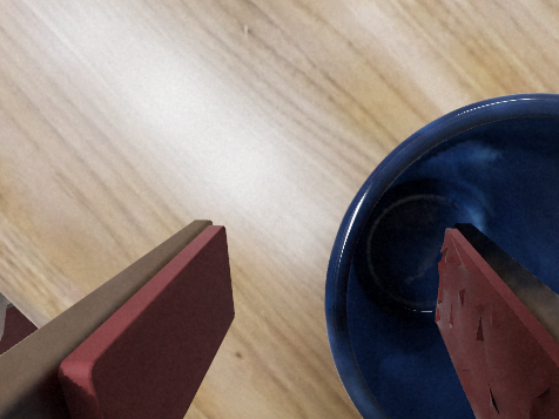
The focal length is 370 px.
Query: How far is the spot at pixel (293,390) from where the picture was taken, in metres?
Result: About 0.179 m from the camera.
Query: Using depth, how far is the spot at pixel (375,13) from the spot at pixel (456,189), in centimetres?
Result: It comes to 8.9 cm.
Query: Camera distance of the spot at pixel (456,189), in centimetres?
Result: Close to 15.6 cm.
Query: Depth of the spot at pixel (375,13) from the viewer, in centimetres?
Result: I'd estimate 17.4 cm.
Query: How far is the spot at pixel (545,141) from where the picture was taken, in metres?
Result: Its depth is about 0.077 m.
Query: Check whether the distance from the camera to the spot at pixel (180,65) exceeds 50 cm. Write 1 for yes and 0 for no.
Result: 0
